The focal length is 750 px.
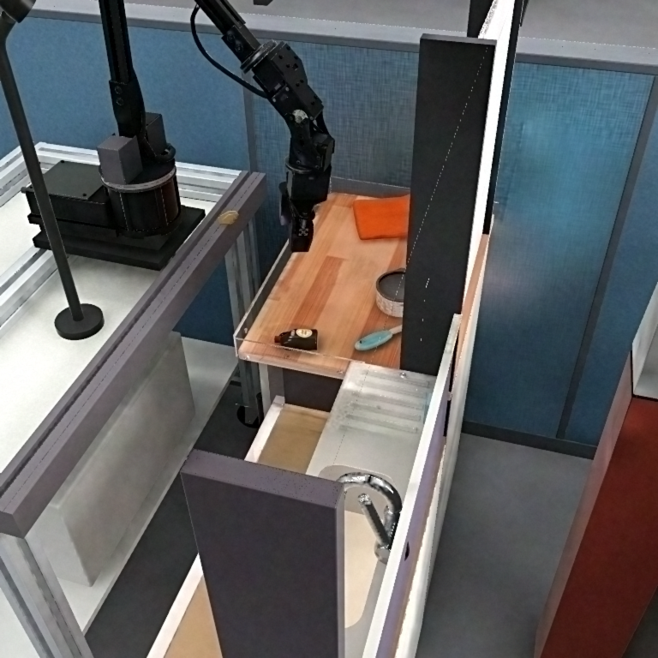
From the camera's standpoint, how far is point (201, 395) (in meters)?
1.341

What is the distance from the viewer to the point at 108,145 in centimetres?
89.0

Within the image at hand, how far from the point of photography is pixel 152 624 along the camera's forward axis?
121.6 centimetres

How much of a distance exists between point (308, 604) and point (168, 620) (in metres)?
0.486

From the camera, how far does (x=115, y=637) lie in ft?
3.935

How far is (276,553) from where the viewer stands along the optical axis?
0.296 m

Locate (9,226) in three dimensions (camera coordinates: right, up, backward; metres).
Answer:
(-0.484, 0.155, -1.135)

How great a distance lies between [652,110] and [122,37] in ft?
2.274

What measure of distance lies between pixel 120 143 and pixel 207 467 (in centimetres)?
70.1

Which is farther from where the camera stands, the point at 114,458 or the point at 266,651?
the point at 114,458

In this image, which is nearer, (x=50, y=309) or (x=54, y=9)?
(x=50, y=309)

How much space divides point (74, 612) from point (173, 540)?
31.6 centimetres

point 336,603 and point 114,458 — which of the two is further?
point 114,458

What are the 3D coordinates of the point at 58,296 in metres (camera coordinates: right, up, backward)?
(-0.362, 0.044, -1.002)

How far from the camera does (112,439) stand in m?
1.033

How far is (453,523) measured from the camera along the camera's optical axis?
53.26 inches

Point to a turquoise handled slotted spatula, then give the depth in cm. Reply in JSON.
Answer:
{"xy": [374, 341], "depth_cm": 91.9}

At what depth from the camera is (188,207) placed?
1.070 meters
